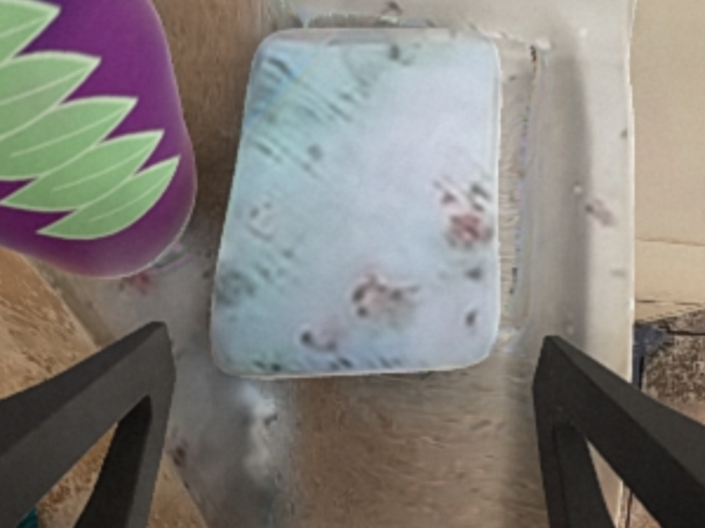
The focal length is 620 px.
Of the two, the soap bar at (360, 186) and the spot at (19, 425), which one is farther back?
soap bar at (360, 186)
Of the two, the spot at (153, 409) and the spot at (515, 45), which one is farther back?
spot at (515, 45)
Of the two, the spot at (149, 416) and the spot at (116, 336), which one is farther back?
spot at (116, 336)
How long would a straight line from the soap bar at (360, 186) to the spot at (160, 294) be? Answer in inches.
2.3
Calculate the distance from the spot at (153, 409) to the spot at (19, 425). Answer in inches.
1.6
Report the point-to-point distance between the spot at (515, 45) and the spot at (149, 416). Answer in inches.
4.6
